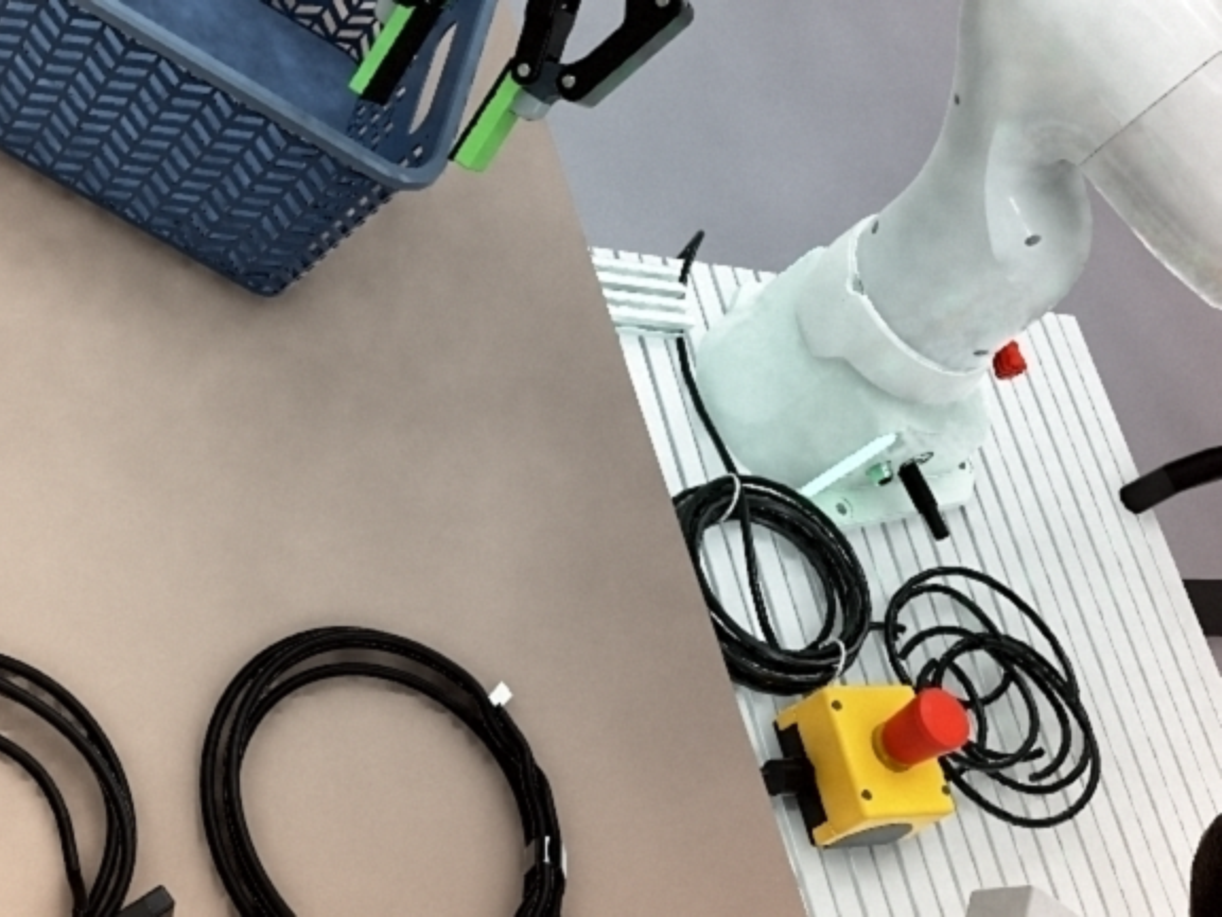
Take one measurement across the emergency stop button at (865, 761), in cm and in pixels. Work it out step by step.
Real span ~ 9.3 cm
Opposite edges: (865, 686), (865, 846)
Span in pixels = 846 - 686 = 160 px
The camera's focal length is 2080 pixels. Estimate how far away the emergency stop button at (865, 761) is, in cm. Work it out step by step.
Depth = focal length * real span / span in pixels = 2080 * 9.3 / 160 = 120.9 cm
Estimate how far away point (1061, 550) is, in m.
1.44
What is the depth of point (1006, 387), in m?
1.51
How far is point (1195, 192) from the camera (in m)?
1.08
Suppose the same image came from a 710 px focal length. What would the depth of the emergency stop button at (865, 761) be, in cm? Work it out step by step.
Depth = focal length * real span / span in pixels = 710 * 9.3 / 160 = 41.3 cm
